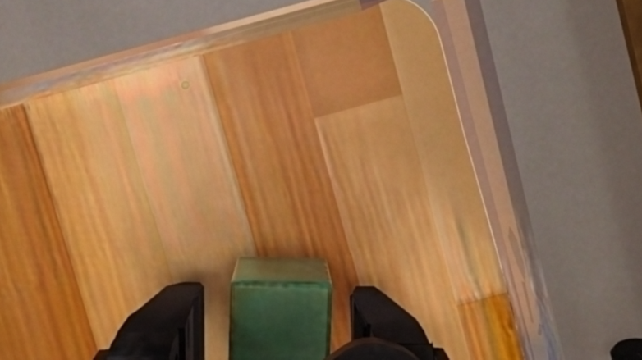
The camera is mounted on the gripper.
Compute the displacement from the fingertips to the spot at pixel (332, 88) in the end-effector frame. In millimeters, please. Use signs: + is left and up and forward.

-19, 71, 22

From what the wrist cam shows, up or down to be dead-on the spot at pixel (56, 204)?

up

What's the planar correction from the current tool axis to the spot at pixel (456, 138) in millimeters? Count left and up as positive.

-60, 55

